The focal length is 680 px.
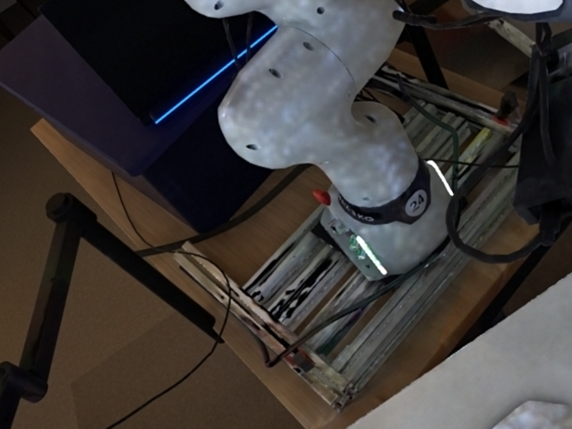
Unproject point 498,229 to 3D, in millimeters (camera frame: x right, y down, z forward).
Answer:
(306, 22, 950)

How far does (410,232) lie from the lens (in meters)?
0.87

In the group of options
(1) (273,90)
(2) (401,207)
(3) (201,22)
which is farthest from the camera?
(3) (201,22)

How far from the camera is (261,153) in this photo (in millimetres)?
681

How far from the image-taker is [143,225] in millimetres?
1305

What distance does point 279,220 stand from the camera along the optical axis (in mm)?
1156

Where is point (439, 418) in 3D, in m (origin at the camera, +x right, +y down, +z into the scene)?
(0.138, 0.184, 0.605)

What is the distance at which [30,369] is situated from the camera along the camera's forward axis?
73.4cm

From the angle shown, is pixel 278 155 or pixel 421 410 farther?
pixel 278 155

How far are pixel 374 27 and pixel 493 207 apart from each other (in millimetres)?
363

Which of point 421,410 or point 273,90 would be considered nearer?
point 421,410

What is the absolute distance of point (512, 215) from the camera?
95.2 centimetres

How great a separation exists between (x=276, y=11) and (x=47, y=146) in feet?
3.47

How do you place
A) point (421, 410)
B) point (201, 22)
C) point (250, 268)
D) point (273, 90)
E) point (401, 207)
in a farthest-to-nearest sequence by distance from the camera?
point (250, 268), point (201, 22), point (401, 207), point (273, 90), point (421, 410)

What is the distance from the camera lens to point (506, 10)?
32.8 centimetres

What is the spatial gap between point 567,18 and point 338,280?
748mm

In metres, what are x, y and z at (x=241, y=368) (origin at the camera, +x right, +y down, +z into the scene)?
(-0.131, 0.461, 2.079)

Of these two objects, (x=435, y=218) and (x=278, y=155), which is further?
(x=435, y=218)

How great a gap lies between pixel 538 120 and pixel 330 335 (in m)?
0.61

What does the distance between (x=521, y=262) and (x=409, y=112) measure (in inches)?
12.87

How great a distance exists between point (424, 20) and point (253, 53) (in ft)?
1.72

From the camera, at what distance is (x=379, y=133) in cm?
76.4

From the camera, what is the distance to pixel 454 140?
1.01 meters
